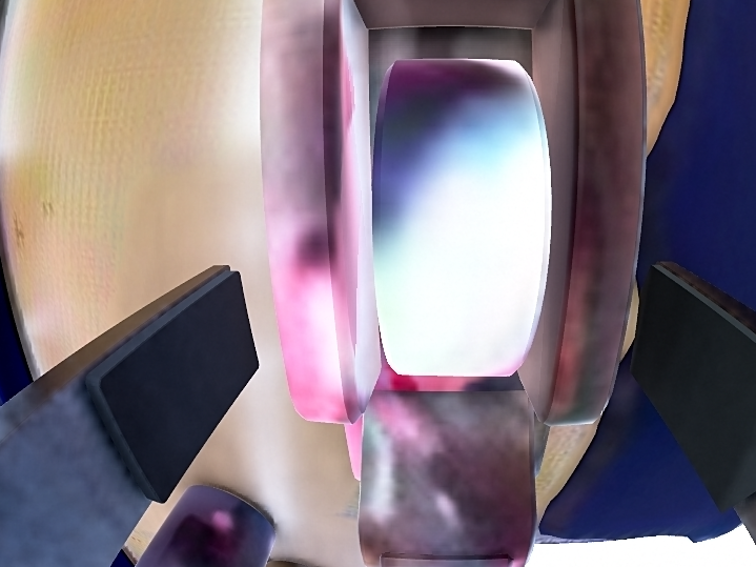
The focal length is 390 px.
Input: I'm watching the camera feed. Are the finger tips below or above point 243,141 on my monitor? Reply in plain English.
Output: In the image, the finger tips are below point 243,141.
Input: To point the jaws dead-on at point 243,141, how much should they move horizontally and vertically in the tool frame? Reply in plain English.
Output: Just 6.0 cm to the left and 3.6 cm up.
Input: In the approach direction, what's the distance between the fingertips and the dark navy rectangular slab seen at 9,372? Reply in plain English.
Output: 2.5 cm.
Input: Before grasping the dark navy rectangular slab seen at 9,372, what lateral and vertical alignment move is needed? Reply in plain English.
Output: Correction is 24.4 cm to the left and 6.4 cm down.
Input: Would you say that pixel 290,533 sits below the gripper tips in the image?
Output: Yes.
